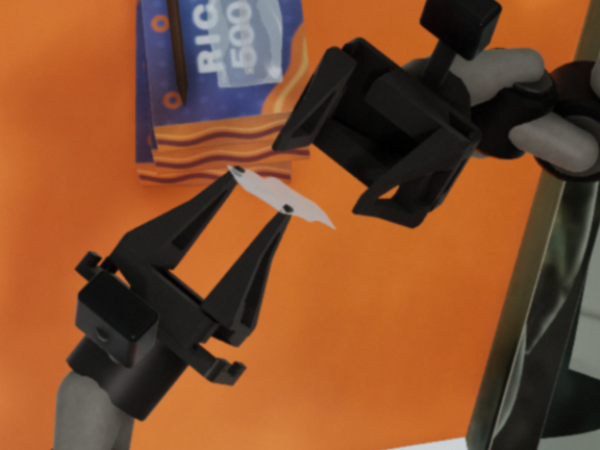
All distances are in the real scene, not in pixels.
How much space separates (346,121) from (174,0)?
182 mm

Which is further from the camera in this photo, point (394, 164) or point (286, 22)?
point (286, 22)

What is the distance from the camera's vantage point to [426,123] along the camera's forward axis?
6.083 feet

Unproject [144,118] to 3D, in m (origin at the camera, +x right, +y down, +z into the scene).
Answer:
(-0.108, -0.074, 2.122)

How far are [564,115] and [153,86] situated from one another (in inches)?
10.69

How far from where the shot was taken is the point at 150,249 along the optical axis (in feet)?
5.579

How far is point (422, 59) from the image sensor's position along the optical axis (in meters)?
1.921

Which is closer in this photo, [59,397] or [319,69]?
[59,397]

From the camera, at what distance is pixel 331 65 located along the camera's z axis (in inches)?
73.02

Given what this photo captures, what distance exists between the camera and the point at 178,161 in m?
2.086

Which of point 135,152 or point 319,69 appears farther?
point 135,152

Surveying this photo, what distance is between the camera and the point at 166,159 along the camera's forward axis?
2080 mm

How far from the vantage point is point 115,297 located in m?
1.627

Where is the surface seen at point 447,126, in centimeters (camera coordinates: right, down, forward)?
(8.9, -6.0, 185.6)

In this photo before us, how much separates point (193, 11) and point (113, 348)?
43.9 cm

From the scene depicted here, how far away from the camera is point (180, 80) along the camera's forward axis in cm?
200.8

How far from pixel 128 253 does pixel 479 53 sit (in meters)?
0.334

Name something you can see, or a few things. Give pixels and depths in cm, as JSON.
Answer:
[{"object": "translucent elongated packet", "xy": [256, 186], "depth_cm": 170.8}, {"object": "rice package", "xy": [186, 129], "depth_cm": 201.8}]
